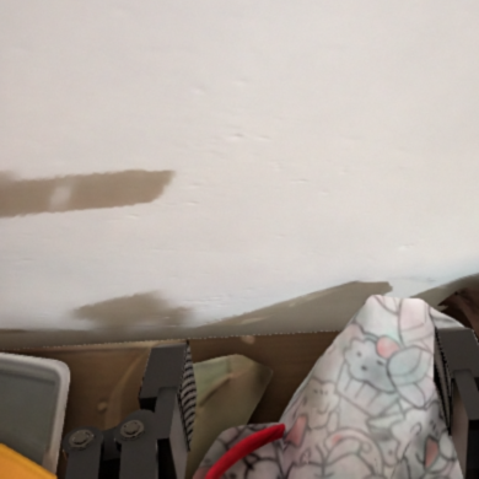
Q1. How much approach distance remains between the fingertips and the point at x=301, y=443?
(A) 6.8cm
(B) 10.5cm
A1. (B)

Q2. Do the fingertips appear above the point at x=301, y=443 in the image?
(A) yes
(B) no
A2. (A)

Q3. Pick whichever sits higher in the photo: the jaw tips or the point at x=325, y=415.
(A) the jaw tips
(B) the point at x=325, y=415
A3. (A)

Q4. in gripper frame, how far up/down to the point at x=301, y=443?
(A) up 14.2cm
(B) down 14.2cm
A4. (B)

